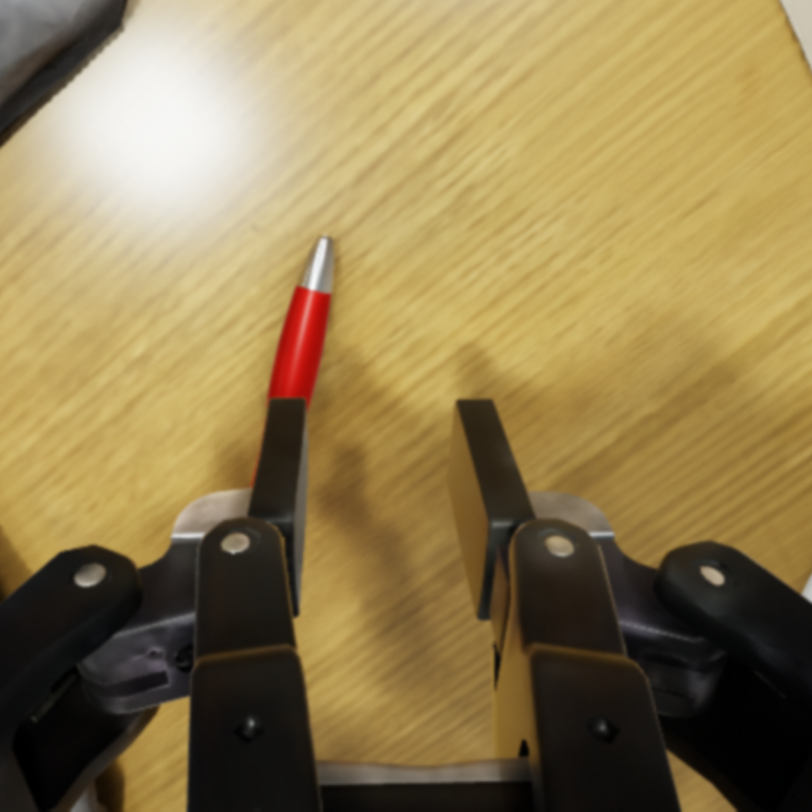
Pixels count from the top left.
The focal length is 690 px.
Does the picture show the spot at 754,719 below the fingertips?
yes
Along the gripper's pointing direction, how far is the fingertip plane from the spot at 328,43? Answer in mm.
approximately 87 millimeters
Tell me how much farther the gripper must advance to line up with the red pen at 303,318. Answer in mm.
approximately 58 millimeters
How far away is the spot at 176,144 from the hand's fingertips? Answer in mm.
approximately 104 millimeters
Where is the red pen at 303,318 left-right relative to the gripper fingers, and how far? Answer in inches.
0.7 inches left
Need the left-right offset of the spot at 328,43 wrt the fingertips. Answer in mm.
10 millimeters left
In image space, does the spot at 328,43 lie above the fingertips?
yes
